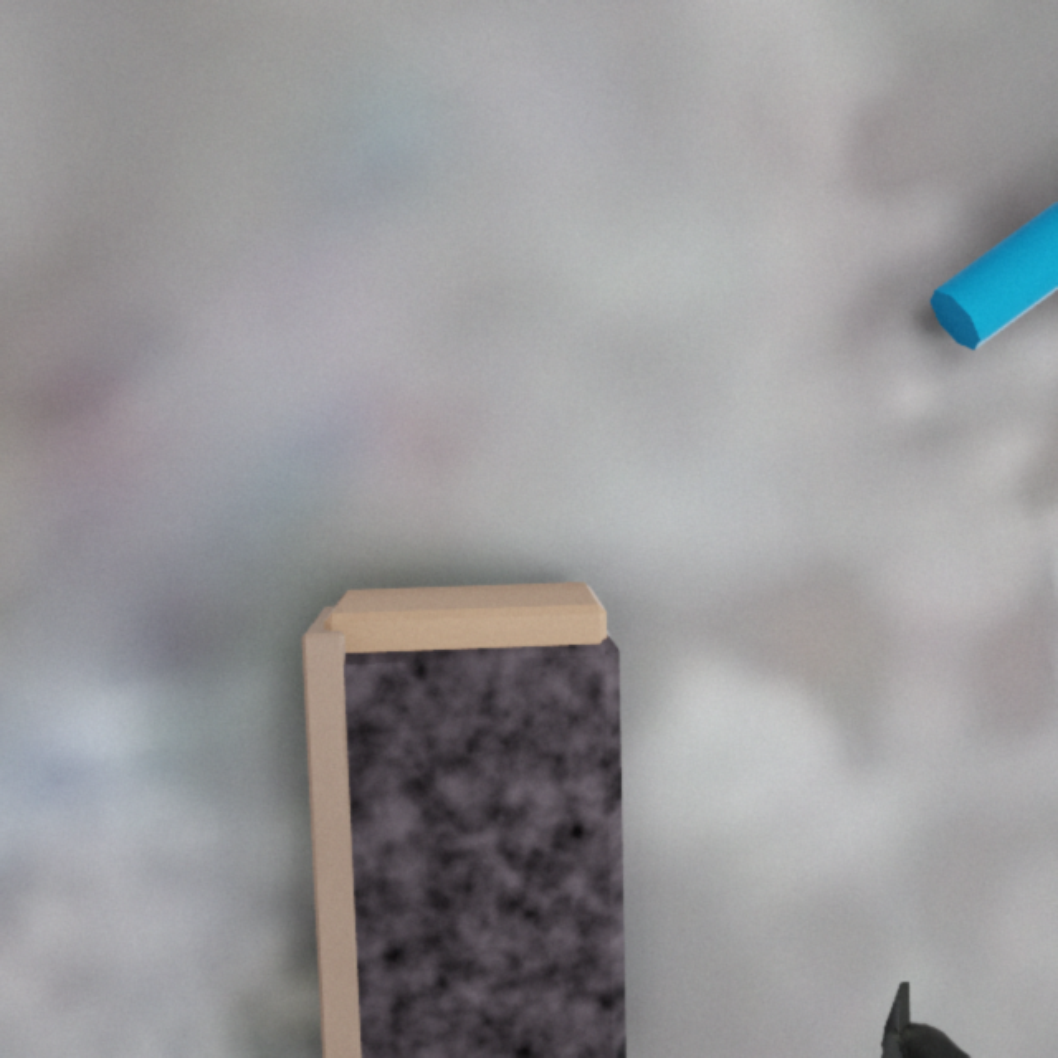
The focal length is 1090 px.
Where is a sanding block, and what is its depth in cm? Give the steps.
Pixel: (462, 700)
Endpoints: (311, 825), (621, 819)
Apparent size = √((621 − 311)² + (825 − 819)²) = 310 px
Real size ≈ 3.9 cm
Distance from the camera = focal length × real size ÷ apparent size = 1090 × 3.9 ÷ 310 = 13.7 cm
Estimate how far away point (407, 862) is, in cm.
13.6
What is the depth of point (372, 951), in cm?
13.7
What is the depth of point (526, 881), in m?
0.137
